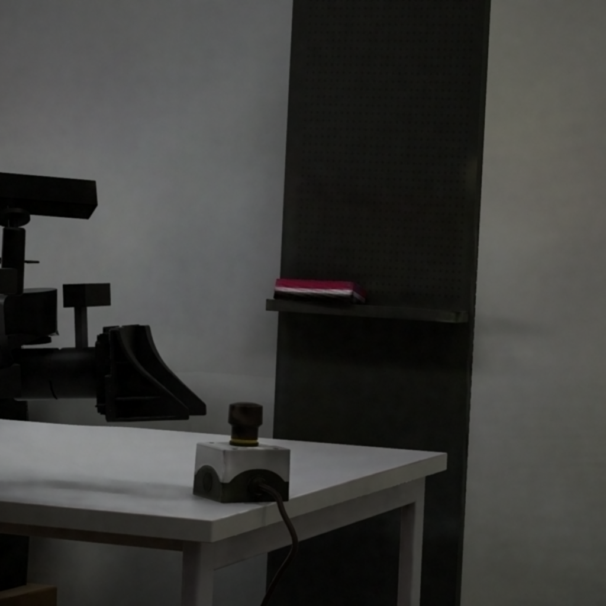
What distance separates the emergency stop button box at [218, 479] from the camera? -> About 2.33 meters
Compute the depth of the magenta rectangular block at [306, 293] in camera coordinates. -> About 3.26 meters
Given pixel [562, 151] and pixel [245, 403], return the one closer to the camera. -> Pixel [245, 403]
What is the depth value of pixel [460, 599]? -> About 3.21 meters
